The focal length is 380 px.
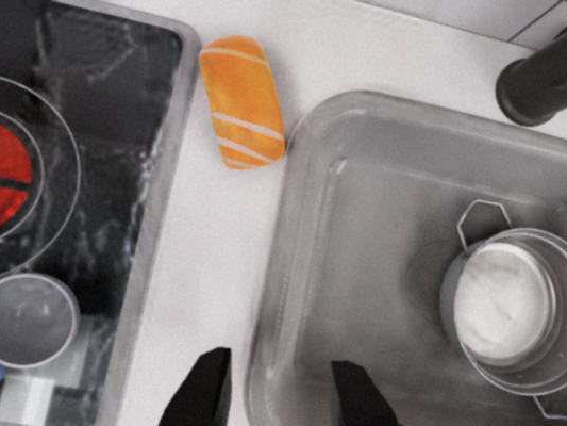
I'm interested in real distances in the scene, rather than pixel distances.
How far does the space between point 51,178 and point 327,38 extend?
0.15 m

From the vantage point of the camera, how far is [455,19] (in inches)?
7.80

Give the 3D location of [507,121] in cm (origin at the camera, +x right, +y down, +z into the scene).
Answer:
(12.0, -4.9, 20.3)

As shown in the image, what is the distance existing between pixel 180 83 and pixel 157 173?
4.4 centimetres

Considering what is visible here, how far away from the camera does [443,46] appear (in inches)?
7.97

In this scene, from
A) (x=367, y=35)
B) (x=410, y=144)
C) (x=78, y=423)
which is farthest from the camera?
(x=410, y=144)

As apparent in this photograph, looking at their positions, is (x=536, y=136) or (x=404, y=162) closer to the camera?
(x=536, y=136)

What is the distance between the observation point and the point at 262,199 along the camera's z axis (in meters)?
0.18

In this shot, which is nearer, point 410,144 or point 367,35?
point 367,35

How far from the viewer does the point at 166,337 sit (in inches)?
6.80

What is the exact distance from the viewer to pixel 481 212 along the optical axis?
0.870 ft

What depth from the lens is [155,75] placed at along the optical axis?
17.9cm

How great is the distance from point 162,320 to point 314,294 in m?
0.10

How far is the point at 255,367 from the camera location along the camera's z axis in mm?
171

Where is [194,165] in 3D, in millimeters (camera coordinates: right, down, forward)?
(-42, -22, 181)

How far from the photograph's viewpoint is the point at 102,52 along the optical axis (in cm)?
17.7

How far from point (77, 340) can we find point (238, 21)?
16.5 cm
